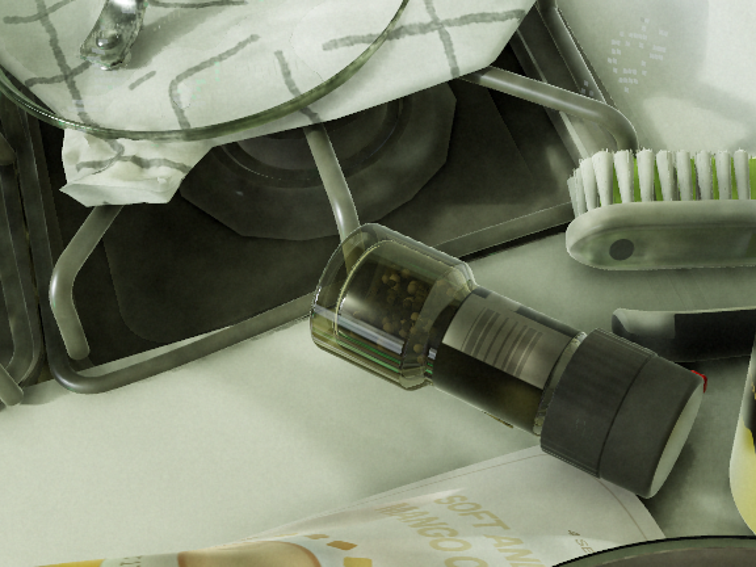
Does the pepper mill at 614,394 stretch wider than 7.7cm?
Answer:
No.
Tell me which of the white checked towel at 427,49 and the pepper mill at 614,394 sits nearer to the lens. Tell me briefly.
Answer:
Should be the pepper mill.
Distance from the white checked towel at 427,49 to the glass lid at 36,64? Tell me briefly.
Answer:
~13.6cm
